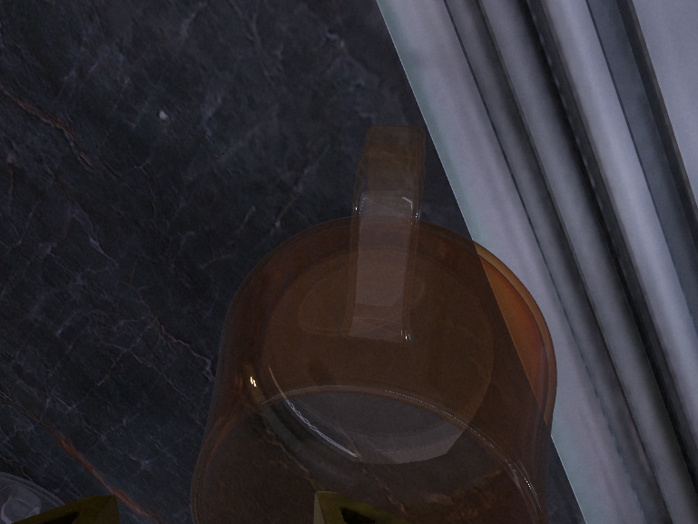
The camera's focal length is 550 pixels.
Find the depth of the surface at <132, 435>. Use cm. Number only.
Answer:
22.0
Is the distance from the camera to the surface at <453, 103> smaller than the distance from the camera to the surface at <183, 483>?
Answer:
Yep
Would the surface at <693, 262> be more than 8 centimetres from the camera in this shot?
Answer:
Yep
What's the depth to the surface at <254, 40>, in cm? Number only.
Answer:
16.5
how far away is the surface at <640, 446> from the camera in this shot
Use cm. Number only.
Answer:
22.7
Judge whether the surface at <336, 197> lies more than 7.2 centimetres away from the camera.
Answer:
Yep
